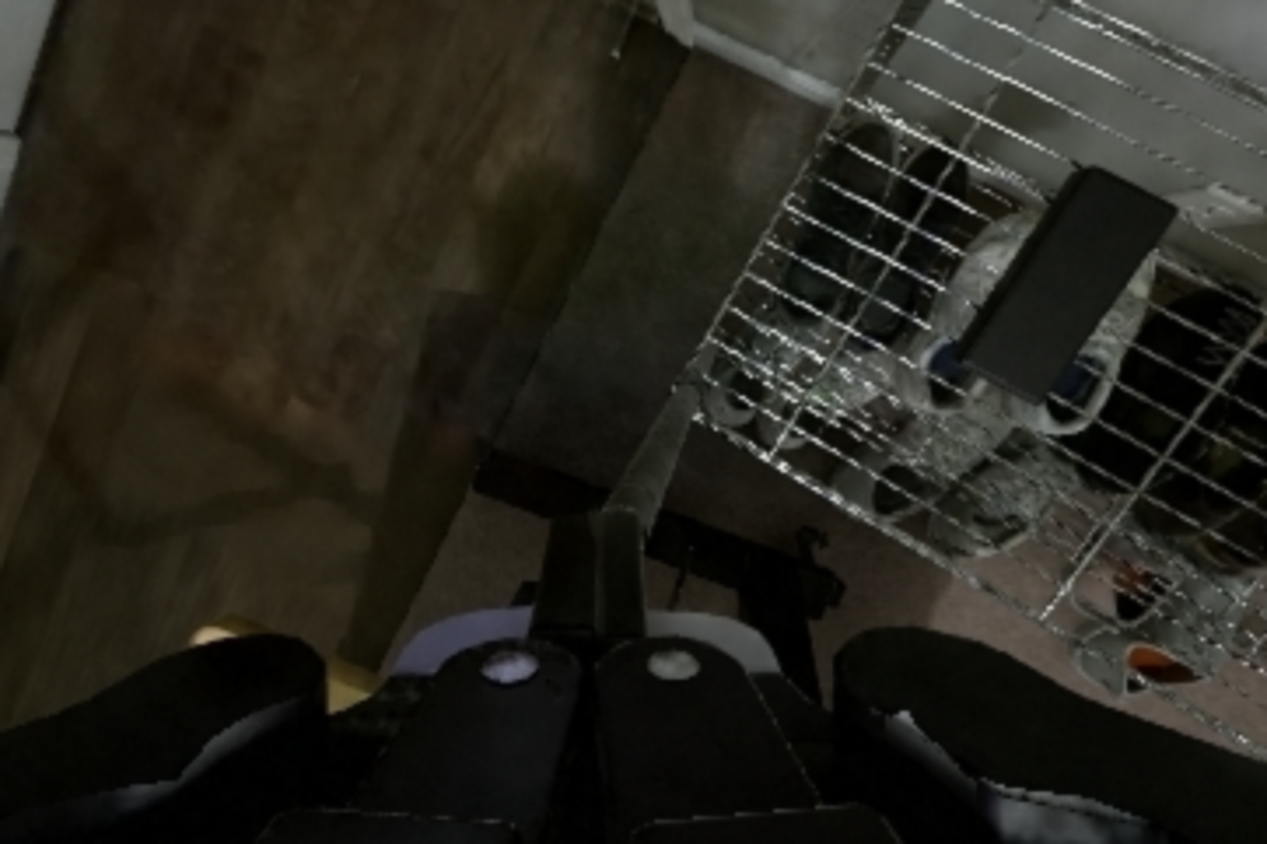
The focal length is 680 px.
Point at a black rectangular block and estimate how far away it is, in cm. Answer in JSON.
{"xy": [1051, 299], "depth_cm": 47.4}
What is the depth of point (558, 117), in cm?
115.7
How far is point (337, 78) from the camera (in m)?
1.227
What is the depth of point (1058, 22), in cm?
57.0
